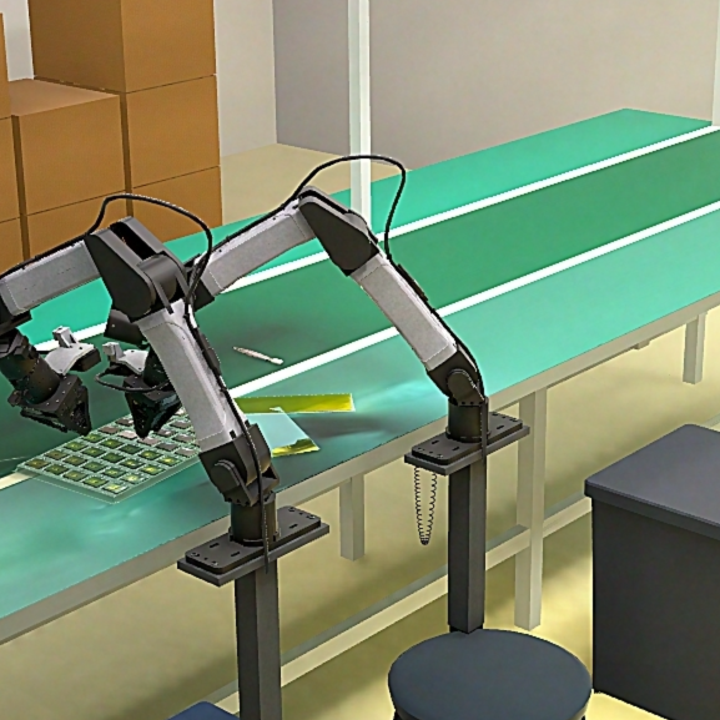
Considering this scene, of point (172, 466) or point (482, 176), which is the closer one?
point (172, 466)

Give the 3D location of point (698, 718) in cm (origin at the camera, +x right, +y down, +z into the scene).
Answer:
(64.0, 67.8, 324.2)

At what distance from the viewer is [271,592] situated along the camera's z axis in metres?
2.32

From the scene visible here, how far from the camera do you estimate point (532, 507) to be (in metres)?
3.53

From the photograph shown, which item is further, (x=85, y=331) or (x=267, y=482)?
(x=85, y=331)

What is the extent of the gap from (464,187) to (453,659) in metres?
1.72

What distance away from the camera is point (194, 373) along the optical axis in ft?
7.31

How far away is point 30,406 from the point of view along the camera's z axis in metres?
2.42

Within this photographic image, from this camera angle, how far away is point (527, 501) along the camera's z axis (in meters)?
3.53

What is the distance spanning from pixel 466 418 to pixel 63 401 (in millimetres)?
605

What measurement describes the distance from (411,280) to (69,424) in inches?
21.28

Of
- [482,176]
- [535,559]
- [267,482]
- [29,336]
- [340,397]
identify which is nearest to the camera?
[267,482]

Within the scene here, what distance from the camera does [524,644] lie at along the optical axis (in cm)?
267.8

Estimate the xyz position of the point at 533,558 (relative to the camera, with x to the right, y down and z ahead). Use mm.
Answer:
(362, 414, 3572)

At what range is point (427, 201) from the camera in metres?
4.00

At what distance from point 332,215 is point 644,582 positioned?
115.5 centimetres

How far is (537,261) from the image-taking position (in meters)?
3.55
